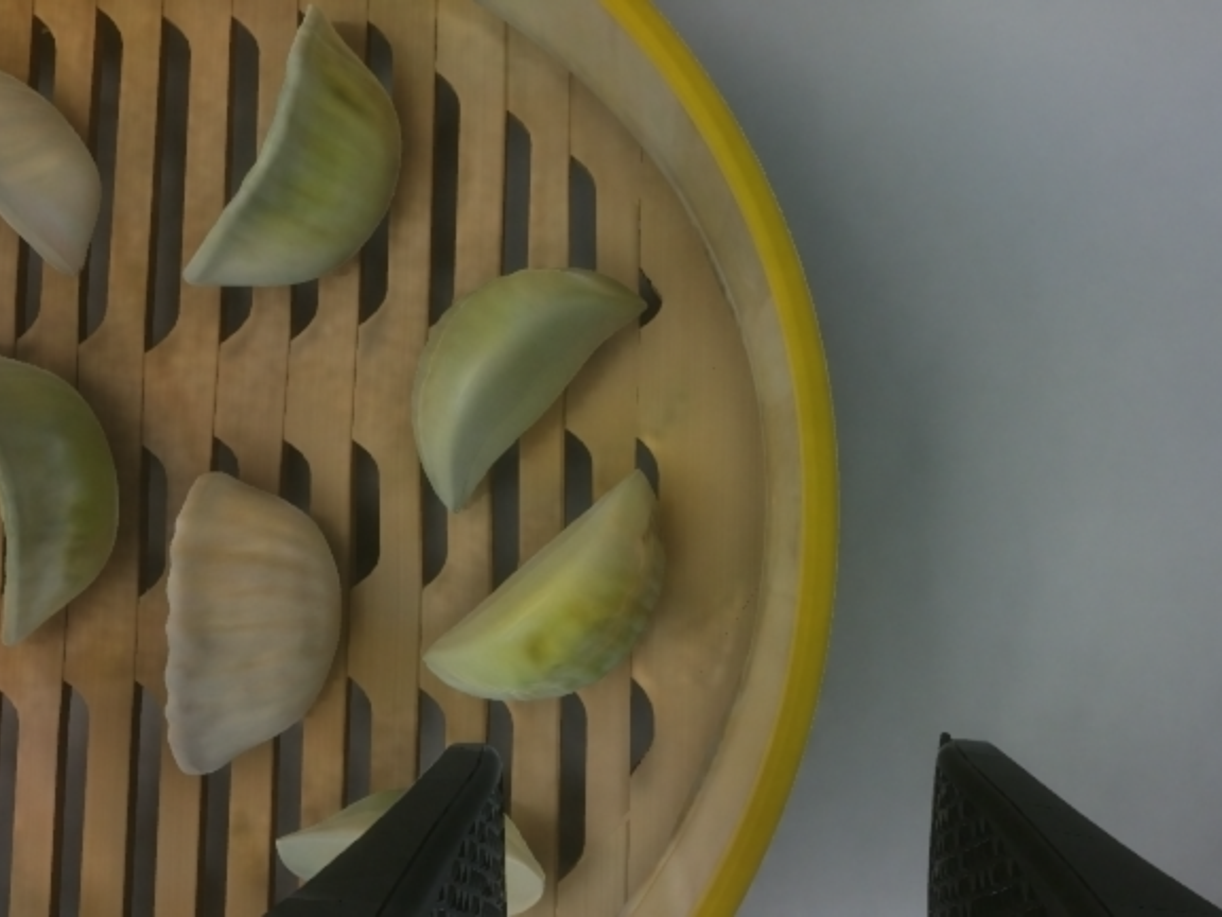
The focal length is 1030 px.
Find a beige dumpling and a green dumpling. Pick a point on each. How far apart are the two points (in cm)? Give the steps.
Beige dumpling: at (225, 695), depth ~ 18.5 cm
Green dumpling: at (321, 107), depth ~ 18.7 cm
Difference in the image plane ~ 10.8 cm
Depth difference = 18.7 - 18.5 = 0.2 cm
Total distance = sqrt(difference in the image plane**2 + depth difference**2) = sqrt(10.8**2 + 0.2**2) = 10.8 cm
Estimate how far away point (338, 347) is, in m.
0.21
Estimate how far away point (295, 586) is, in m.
0.19
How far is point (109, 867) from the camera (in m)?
0.20
